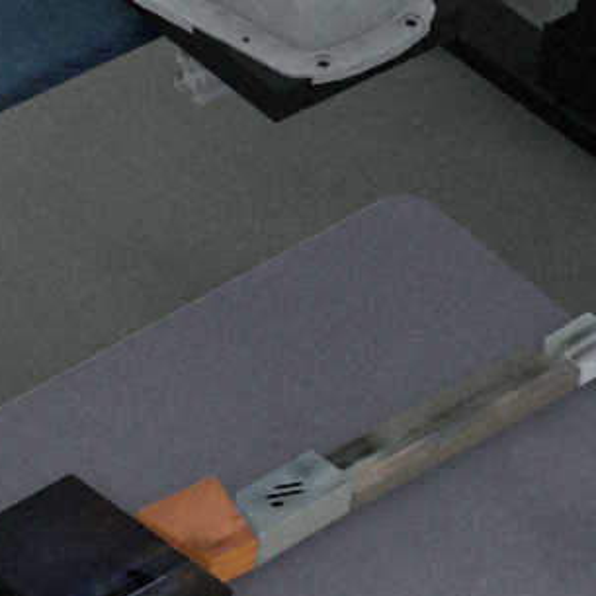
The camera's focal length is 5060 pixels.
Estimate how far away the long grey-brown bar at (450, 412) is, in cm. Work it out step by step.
Real size ≈ 5.2 cm
Opposite edges: (440, 392), (469, 447)
Size in pixels = √((469 - 440)² + (447 - 392)²) = 62 px
Distance = focal length · real size / size in pixels = 5060 · 5.2 / 62 = 424.4 cm
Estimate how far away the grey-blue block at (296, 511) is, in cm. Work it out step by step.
Real size ≈ 5.6 cm
Opposite edges: (273, 472), (310, 534)
Size in pixels = √((310 - 273)² + (534 - 472)²) = 72 px
Distance = focal length · real size / size in pixels = 5060 · 5.6 / 72 = 393.6 cm
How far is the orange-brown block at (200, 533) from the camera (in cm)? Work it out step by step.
Real size ≈ 8.1 cm
Opposite edges: (174, 494), (230, 578)
Size in pixels = √((230 - 174)² + (578 - 494)²) = 101 px
Distance = focal length · real size / size in pixels = 5060 · 8.1 / 101 = 405.8 cm
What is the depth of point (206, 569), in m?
3.905
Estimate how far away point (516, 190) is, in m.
4.583
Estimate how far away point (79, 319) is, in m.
4.428
